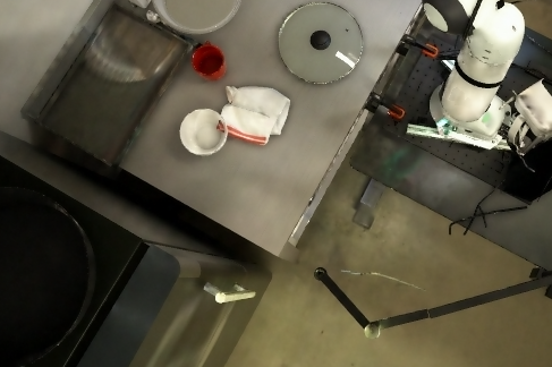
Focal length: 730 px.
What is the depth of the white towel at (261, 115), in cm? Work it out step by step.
Physical size ≈ 17.8 cm
Edges: (223, 108), (285, 120)
Size in the image = sqrt((285 - 223)^2 + (120 - 108)^2) = 63 px
Depth = focal length * physical size / size in the image = 730 * 17.8 / 63 = 206.3 cm
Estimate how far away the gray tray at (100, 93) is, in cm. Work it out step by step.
Physical size ≈ 41.8 cm
Edges: (75, 146), (153, 22)
Size in the image = sqrt((153 - 75)^2 + (146 - 22)^2) = 146 px
Depth = focal length * physical size / size in the image = 730 * 41.8 / 146 = 209.0 cm
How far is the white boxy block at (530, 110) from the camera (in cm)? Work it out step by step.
Physical size ≈ 14.3 cm
Edges: (520, 93), (548, 139)
Size in the image = sqrt((548 - 520)^2 + (139 - 93)^2) = 54 px
Depth = focal length * physical size / size in the image = 730 * 14.3 / 54 = 193.3 cm
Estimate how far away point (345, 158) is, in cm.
299.6
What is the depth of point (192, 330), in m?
1.584
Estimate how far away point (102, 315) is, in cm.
118.6
